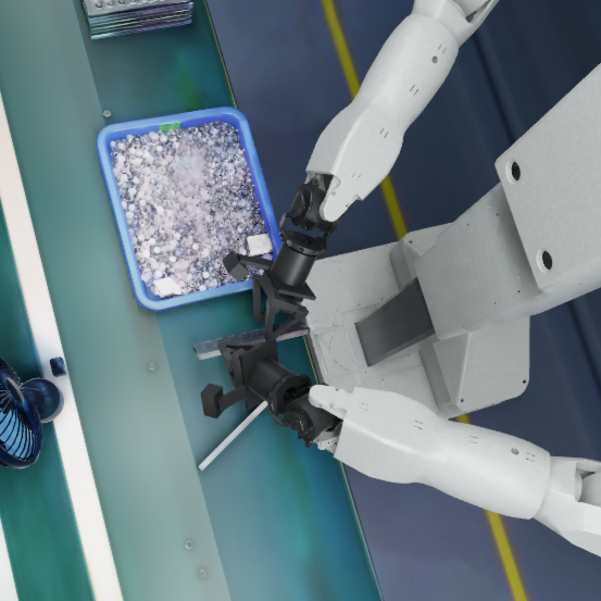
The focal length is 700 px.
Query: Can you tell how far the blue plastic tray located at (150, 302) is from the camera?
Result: The depth is 46.2 inches.
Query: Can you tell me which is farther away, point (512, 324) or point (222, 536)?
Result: Point (512, 324) is further away.
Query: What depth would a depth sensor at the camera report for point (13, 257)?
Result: It's roughly 46.4 inches from the lens.
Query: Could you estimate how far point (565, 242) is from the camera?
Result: Somewhere near 32.2 inches.
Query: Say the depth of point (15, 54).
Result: 49.8 inches from the camera.
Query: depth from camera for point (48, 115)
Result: 49.2 inches, roughly.
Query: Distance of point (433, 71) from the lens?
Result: Depth: 40.6 inches.
